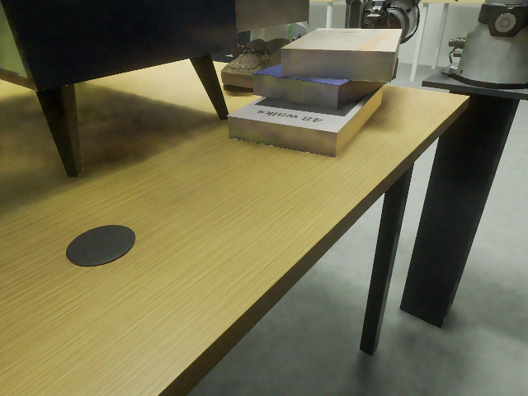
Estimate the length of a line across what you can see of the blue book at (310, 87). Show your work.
True size ≈ 18.6 cm
Endpoints: (252, 77), (362, 96)
Apparent size = √((362 - 252)² + (96 - 77)²) = 112 px
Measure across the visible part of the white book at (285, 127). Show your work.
True size ≈ 22.1 cm
Endpoints: (229, 133), (366, 120)
Apparent size = √((366 - 229)² + (133 - 120)²) = 138 px
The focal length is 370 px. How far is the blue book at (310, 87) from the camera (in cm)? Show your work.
Distance = focal length · true size / apparent size = 370 · 18.6 / 112 = 61.4 cm
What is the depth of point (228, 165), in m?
0.486
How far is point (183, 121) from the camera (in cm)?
64.2
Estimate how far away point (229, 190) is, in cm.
42.7
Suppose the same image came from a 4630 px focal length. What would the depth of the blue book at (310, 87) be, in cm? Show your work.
Distance = focal length · true size / apparent size = 4630 · 18.6 / 112 = 768.9 cm
